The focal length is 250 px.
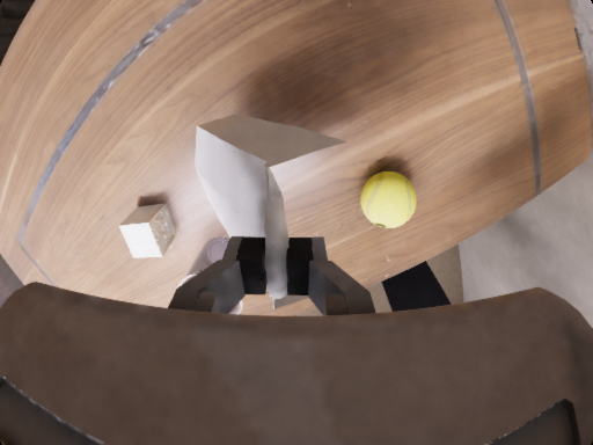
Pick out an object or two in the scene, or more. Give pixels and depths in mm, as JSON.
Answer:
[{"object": "white cube", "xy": [144, 227], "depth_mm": 277}, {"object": "white folded sheet", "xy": [235, 160], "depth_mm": 116}, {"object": "yellow tennis ball", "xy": [386, 194], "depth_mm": 253}]

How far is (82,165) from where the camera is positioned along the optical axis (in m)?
0.283

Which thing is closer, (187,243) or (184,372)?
(184,372)

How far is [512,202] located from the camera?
0.320 m

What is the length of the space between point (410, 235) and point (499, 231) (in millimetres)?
850

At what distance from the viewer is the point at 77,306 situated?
0.165ft

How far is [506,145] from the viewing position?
0.273m

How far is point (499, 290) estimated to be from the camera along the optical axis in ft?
3.281

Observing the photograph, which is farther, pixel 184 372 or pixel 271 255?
pixel 271 255

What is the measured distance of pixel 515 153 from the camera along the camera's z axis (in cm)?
27.8

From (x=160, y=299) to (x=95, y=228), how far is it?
7.05 inches

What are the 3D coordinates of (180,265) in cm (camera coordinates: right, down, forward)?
(-18.8, 7.0, 37.6)

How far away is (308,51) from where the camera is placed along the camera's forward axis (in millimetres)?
230

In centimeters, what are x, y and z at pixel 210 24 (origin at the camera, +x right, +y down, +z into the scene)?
(-9.5, -21.7, 20.9)

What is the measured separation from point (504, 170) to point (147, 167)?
1.697 ft

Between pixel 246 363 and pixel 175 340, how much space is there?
17mm

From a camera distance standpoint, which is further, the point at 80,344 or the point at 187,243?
the point at 187,243

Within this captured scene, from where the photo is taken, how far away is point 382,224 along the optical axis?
27.1 centimetres
